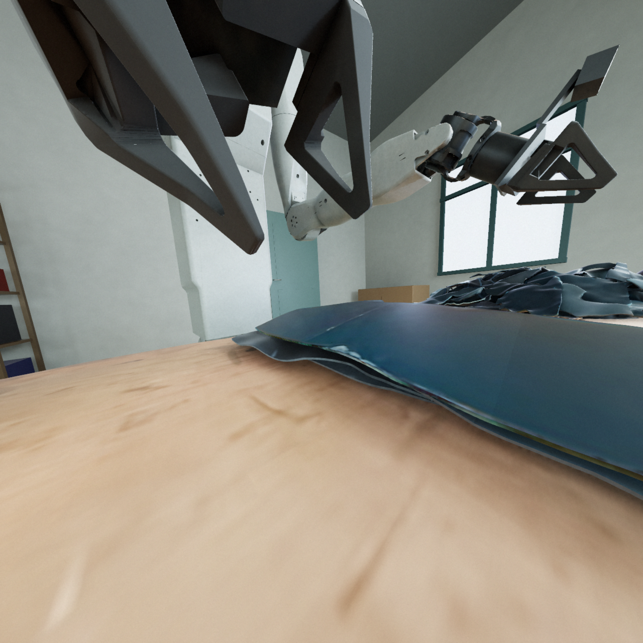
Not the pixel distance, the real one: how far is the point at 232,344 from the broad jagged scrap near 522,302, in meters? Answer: Around 0.352m
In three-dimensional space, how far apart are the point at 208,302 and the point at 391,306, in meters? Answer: Around 0.408m
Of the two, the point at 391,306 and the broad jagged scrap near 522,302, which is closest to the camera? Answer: The point at 391,306
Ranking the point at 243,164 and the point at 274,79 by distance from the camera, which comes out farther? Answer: The point at 243,164
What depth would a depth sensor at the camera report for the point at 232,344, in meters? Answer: Around 0.169m
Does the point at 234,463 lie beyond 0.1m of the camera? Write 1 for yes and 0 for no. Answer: 0
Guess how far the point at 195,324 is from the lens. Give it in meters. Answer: Around 0.467m
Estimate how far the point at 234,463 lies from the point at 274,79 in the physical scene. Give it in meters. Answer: Around 0.196m
